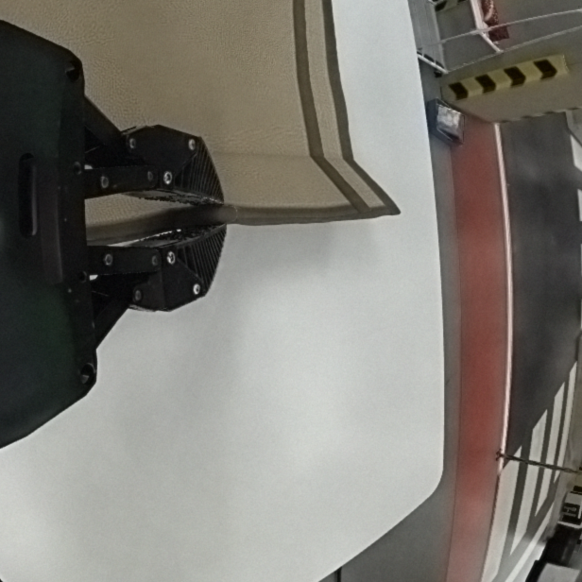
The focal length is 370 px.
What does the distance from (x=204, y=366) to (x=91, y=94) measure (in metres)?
0.223

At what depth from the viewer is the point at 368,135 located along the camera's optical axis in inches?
15.15

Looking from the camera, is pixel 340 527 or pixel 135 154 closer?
pixel 135 154

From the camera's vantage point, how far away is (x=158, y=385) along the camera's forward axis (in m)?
0.269

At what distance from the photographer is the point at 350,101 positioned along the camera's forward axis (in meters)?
0.365

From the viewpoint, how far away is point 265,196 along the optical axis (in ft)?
0.849

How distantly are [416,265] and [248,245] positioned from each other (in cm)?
23.6

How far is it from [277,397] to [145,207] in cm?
20.9

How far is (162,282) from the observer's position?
133mm

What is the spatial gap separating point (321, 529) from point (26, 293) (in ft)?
1.403

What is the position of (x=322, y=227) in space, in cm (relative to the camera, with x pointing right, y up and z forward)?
(3.0, 6.2, 35.4)

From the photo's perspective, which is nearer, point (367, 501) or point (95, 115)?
point (95, 115)

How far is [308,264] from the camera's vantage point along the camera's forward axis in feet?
1.138

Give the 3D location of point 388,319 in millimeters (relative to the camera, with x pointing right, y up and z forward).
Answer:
(113, -34, 419)

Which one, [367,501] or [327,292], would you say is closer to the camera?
[327,292]

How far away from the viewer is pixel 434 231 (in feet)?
1.531

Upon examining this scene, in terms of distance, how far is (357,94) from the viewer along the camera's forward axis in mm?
371

